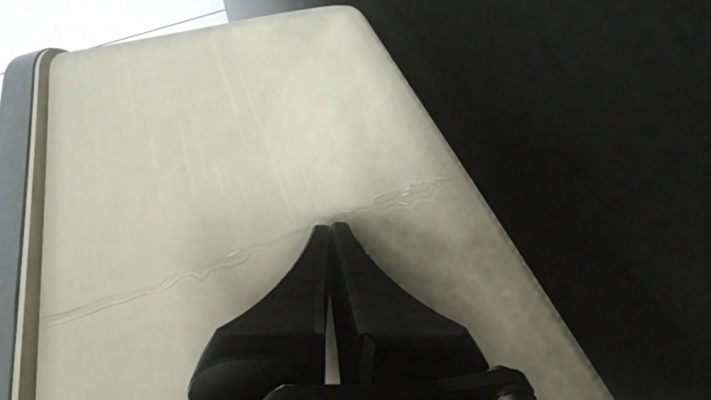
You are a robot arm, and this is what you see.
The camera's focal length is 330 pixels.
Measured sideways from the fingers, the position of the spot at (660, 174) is 12.7 cm to the right.
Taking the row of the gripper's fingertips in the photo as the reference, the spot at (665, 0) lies above it.
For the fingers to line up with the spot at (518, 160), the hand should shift 10.9 cm to the right.
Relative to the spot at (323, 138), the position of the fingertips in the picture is lower.
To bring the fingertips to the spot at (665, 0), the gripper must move 10.8 cm to the right, 8.5 cm up and 0.9 cm forward.
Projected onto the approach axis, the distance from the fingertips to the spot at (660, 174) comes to 0.7 cm.
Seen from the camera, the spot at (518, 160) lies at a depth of 18.5 cm.
